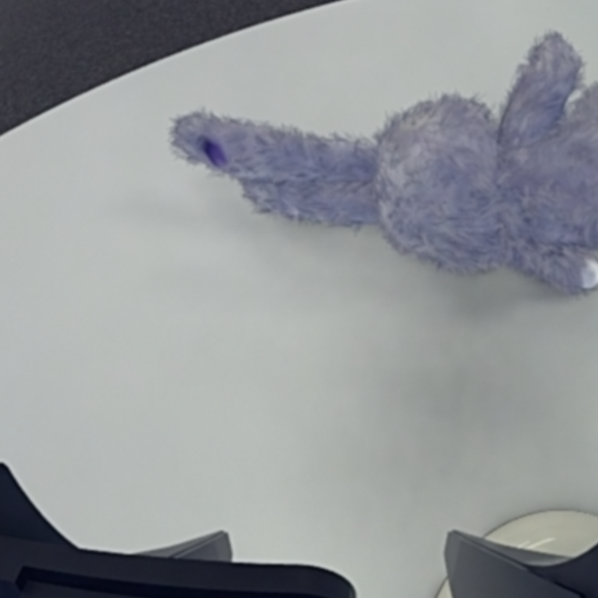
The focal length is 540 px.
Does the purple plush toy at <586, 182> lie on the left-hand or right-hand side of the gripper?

Right, no doubt.

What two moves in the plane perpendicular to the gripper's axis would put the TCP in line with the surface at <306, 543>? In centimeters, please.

It's 2.1 cm left and 14.7 cm down in the gripper's frame.

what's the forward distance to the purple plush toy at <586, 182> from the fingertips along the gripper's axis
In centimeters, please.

Roughly 21.5 cm ahead of the tips.

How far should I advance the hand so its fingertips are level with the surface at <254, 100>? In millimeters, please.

420 mm more.

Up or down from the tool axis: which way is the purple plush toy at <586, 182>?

Shift up.

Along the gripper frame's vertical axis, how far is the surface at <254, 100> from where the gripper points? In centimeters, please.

Go 9.9 cm up.

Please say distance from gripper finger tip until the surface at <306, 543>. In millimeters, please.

Around 191 mm, I'd say.

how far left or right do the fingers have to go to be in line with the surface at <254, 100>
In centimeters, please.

8.0 cm left, approximately.

